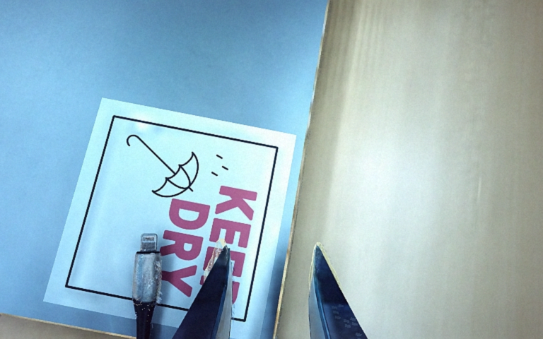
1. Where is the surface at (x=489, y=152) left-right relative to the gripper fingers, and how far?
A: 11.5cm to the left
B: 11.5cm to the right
B: 11.5cm to the right
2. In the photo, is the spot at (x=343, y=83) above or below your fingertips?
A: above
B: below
A: above
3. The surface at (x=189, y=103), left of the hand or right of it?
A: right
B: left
B: left
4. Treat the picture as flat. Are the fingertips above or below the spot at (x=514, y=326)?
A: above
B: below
A: above
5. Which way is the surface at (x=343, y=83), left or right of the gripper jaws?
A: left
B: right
B: right
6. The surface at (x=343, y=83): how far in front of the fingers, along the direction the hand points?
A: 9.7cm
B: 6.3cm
A: 9.7cm
